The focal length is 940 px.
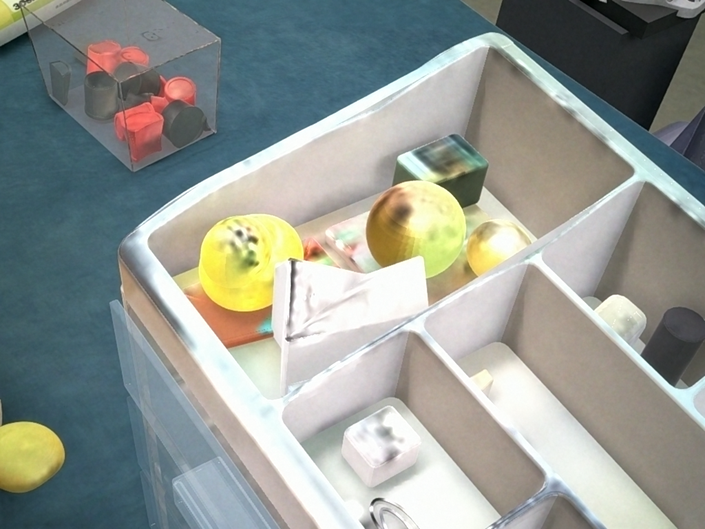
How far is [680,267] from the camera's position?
30.9cm

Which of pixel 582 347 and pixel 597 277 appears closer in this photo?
pixel 582 347

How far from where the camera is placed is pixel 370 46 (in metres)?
0.786

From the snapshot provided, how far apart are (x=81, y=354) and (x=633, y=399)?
1.119ft

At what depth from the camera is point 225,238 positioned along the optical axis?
0.939 ft

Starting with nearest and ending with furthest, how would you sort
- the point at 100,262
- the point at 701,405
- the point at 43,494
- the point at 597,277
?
the point at 701,405
the point at 597,277
the point at 43,494
the point at 100,262

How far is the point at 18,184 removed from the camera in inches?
24.20

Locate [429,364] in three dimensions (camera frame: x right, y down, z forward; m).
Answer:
(0.023, 0.030, 0.279)

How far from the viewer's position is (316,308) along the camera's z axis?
290 millimetres

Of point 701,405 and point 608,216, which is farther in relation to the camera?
point 608,216

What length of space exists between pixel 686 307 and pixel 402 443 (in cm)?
11.0

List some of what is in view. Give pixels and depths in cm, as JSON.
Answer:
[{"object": "yellow ball", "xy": [409, 228], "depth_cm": 30.8}, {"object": "white die", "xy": [374, 445], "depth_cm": 27.6}, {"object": "clear box", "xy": [169, 85], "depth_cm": 61.3}]

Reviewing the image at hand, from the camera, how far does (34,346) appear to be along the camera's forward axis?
20.75 inches

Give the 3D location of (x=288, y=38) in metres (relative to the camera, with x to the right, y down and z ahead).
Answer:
(-0.052, -0.186, 0.777)

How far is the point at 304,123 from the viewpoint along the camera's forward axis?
0.701 meters

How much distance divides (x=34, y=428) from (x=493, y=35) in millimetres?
249

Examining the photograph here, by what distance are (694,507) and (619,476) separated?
26 millimetres

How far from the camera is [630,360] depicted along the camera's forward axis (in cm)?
27.5
